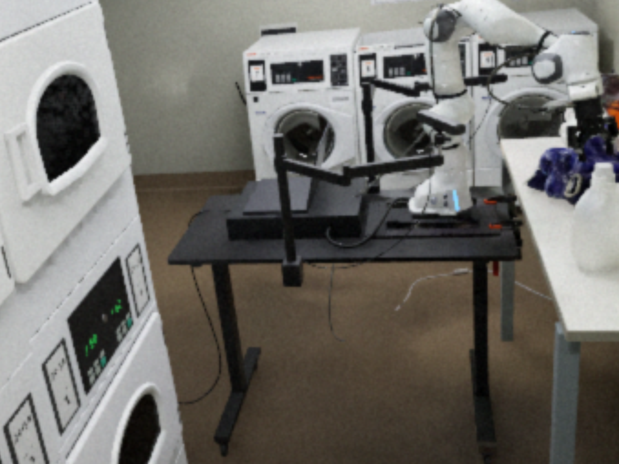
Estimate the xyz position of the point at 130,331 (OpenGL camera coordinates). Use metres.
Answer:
(-0.507, -0.280, -2.054)

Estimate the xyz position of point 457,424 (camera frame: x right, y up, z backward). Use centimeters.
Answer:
(58.1, -76.0, -296.6)

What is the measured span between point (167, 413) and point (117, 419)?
14.66 inches

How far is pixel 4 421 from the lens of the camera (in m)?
1.417

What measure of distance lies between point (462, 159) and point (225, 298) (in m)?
1.071

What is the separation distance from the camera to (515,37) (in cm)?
216.2

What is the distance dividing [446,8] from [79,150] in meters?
1.221

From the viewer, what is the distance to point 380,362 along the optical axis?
3.387 m

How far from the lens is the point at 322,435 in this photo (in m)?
2.966

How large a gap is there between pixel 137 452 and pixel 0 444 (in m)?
0.670

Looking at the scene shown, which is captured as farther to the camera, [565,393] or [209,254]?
[209,254]

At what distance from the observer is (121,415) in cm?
193.3

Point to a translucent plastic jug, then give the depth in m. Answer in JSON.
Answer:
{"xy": [601, 249], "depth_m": 2.052}

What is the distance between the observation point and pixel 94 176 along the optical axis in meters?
1.793

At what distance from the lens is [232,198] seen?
3050 mm

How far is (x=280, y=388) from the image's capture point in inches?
128.78
